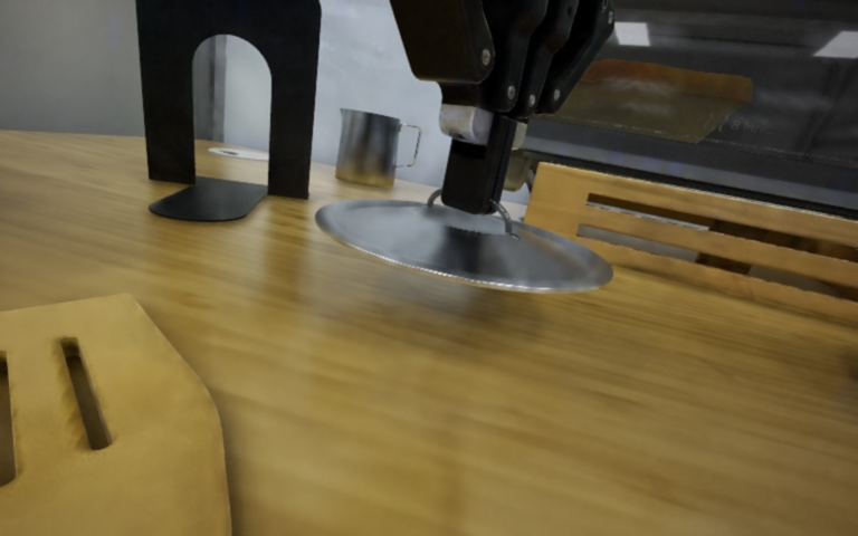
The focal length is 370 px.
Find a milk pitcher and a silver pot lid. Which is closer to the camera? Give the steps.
Milk pitcher: pixel (361, 144), depth ≈ 44.1 cm
Silver pot lid: pixel (363, 229), depth ≈ 13.5 cm
Depths: 13.5 < 44.1
Answer: silver pot lid
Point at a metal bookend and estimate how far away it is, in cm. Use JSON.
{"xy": [162, 45], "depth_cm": 26.0}
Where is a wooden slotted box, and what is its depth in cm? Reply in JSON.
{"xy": [749, 231], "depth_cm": 26.5}
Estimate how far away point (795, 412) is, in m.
0.133
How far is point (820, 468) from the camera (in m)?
0.106
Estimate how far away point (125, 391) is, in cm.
7.8
